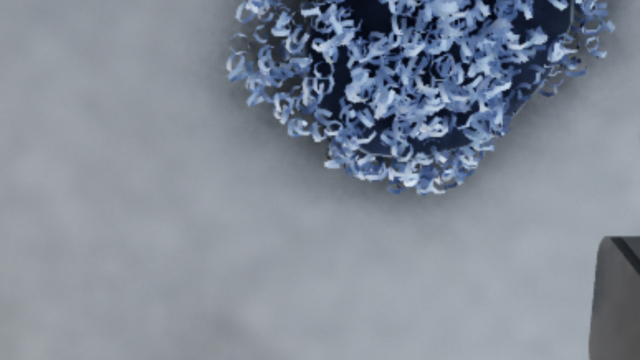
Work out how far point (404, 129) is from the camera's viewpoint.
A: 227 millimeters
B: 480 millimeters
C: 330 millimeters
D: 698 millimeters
A
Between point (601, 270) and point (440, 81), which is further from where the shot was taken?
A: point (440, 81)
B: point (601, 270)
A
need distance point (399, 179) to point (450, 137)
15 millimeters
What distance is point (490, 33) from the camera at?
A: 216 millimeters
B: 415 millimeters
A
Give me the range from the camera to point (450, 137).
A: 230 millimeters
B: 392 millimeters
A
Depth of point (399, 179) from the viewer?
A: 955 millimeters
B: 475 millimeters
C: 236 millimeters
C
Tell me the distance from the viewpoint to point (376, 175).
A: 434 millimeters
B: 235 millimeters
B
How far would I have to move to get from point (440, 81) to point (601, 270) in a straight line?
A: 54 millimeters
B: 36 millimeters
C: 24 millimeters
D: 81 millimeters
D
